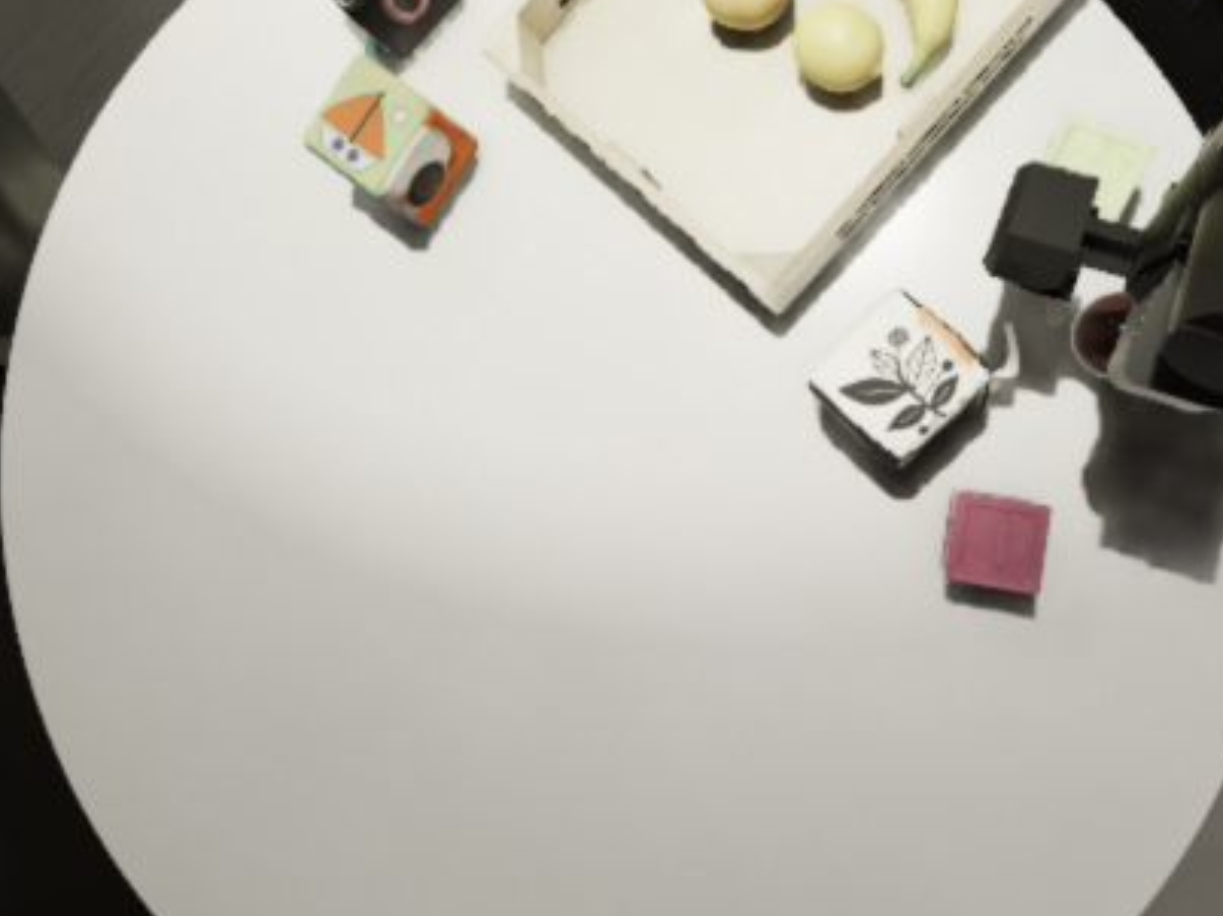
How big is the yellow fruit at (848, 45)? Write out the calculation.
Real span ≈ 5.9 cm
Edges: (790, 45), (885, 45)
Span in pixels = 885 - 790 = 95 px
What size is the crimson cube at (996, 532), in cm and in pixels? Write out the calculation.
Real span ≈ 5.4 cm
Edges: (988, 587), (1002, 496)
Span in pixels = sqrt((1002 - 988)^2 + (587 - 496)^2) = 92 px
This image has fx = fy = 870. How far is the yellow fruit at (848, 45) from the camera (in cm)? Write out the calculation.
Depth = focal length * real span / span in pixels = 870 * 5.9 / 95 = 54.0 cm
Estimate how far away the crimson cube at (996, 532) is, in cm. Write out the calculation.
Depth = focal length * real span / span in pixels = 870 * 5.4 / 92 = 51.1 cm
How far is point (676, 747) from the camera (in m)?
0.613
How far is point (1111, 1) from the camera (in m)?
1.212
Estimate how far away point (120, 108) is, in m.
0.751
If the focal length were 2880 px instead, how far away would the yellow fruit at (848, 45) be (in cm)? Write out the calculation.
Depth = focal length * real span / span in pixels = 2880 * 5.9 / 95 = 178.9 cm
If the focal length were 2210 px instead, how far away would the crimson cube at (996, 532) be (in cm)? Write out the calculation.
Depth = focal length * real span / span in pixels = 2210 * 5.4 / 92 = 129.7 cm
